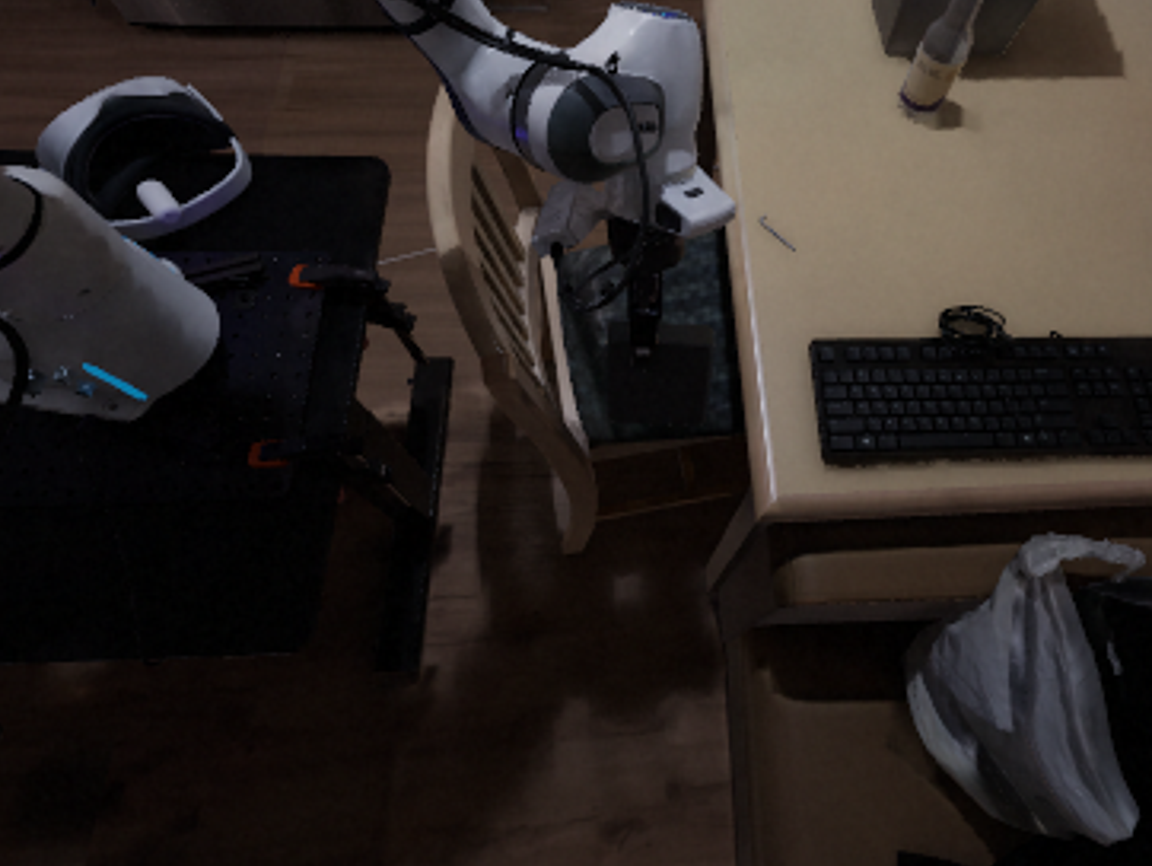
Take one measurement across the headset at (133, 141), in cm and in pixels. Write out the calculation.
Real size: about 19.2 cm
Edge pixels: (107, 89), (177, 229)
Size in the image = sqrt((177 - 107)^2 + (229 - 89)^2) = 157 px
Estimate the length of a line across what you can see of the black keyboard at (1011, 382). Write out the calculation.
Real size: about 14.1 cm
Edge pixels: (1010, 334), (1013, 458)
Size in the image = sqrt((1013 - 1010)^2 + (458 - 334)^2) = 124 px
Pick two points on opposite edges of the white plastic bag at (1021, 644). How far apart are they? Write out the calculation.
Real size: about 32.7 cm
Edge pixels: (1017, 827), (1024, 544)
Size in the image = sqrt((1024 - 1017)^2 + (827 - 544)^2) = 283 px
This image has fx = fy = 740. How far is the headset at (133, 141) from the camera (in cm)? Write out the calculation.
Distance = focal length * real size / size in the image = 740 * 19.2 / 157 = 90.5 cm
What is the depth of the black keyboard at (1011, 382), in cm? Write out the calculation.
Distance = focal length * real size / size in the image = 740 * 14.1 / 124 = 84.1 cm
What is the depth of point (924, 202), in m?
0.974
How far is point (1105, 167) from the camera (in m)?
1.023
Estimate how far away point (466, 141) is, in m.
0.886
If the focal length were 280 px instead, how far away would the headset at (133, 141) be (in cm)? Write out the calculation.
Distance = focal length * real size / size in the image = 280 * 19.2 / 157 = 34.2 cm
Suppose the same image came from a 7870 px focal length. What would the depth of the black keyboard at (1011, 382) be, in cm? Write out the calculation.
Distance = focal length * real size / size in the image = 7870 * 14.1 / 124 = 894.9 cm
